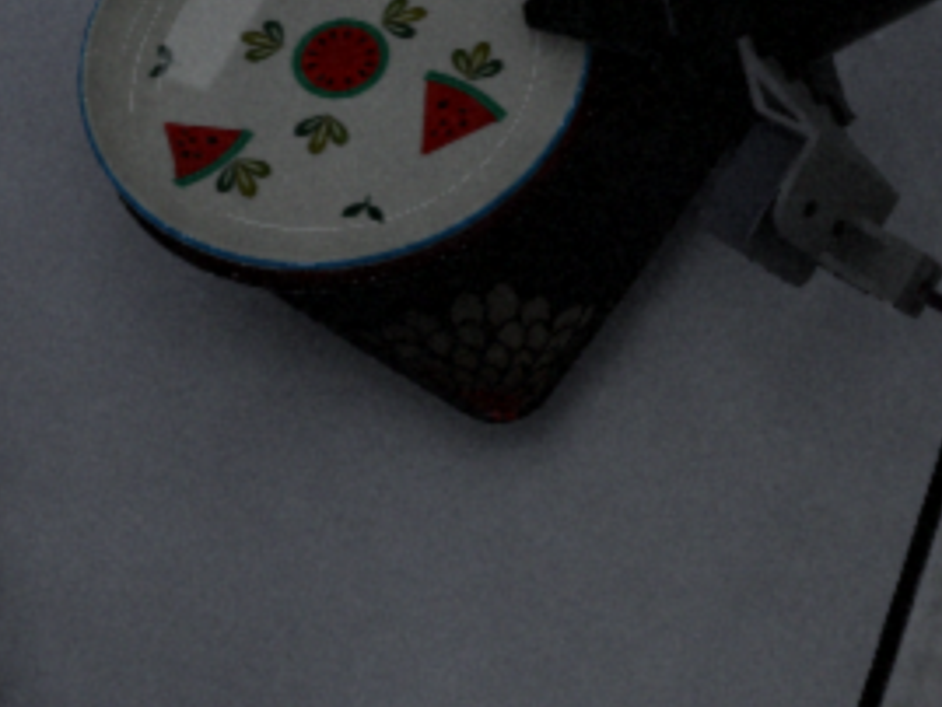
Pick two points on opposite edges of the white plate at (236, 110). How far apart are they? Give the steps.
True size ≈ 17.7 cm
Edges: (81, 107), (524, 22)
Apparent size = sqrt((524 - 81)^2 + (107 - 22)^2) = 451 px
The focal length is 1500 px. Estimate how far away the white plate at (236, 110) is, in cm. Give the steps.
Distance from the camera = focal length * true size / apparent size = 1500 * 17.7 / 451 = 58.9 cm
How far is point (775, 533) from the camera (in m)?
0.583
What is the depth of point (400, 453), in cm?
61.0
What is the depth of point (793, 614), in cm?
56.7
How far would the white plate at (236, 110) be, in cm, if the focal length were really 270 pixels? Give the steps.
Distance from the camera = focal length * true size / apparent size = 270 * 17.7 / 451 = 10.6 cm
